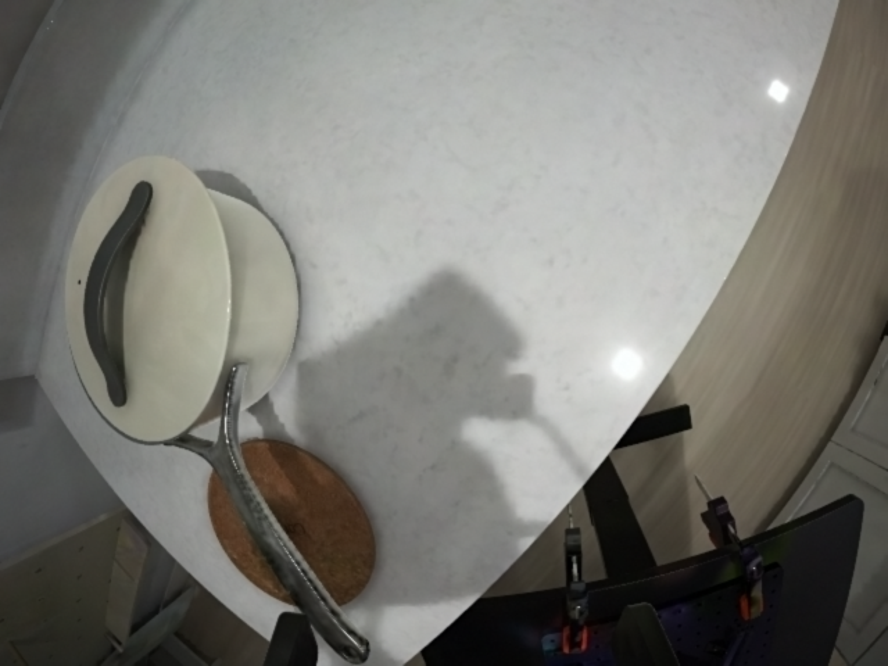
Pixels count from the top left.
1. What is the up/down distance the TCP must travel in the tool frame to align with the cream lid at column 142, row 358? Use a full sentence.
Viewed through the wrist-mounted camera, the cream lid is displaced vertically from the gripper's boresight by 0.027 m up.
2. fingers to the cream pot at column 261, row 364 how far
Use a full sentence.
Measured at the fingertips, my distance to the cream pot is 0.230 m.
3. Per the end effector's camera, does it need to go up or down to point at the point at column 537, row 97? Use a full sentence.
To point right at the point at column 537, row 97, the image-frame shift for the gripper is up.
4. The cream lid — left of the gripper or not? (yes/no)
Yes.
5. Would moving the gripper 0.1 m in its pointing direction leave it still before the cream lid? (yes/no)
Yes.
